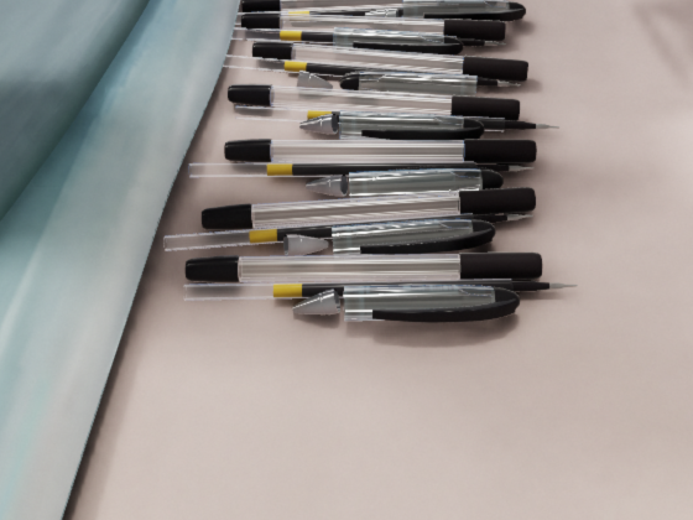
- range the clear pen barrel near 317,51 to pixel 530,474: 210 millimeters
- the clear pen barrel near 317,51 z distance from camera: 368 millimeters
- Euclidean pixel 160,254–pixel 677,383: 185 millimeters
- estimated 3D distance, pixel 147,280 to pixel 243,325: 41 millimeters
